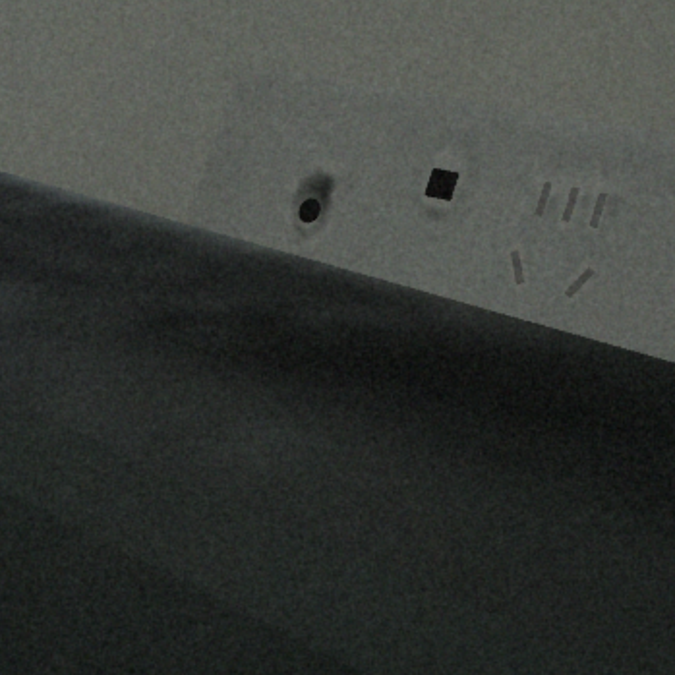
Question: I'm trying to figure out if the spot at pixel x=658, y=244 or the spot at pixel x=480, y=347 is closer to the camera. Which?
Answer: spot at pixel x=480, y=347

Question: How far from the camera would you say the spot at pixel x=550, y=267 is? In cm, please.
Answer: 26.3

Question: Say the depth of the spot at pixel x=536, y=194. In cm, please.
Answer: 26.9

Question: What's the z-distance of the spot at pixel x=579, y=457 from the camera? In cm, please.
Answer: 8.8

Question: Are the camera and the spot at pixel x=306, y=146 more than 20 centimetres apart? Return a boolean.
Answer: True

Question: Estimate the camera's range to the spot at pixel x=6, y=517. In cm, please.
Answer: 10.0

